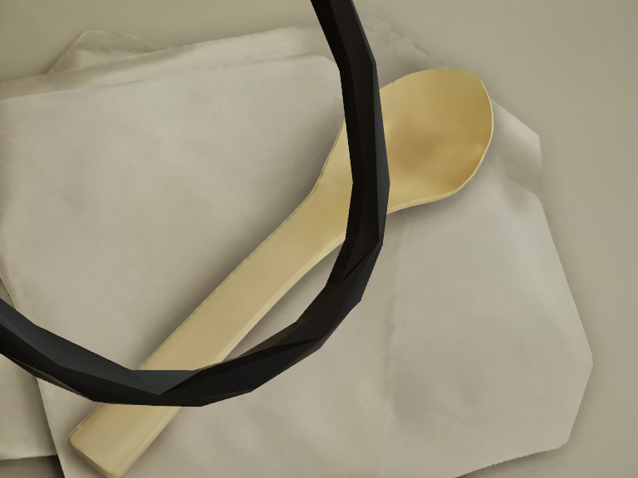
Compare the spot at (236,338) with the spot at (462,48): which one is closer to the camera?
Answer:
The spot at (236,338).
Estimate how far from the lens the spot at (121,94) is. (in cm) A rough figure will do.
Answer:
54cm.
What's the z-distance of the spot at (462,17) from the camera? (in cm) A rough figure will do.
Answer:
58cm.
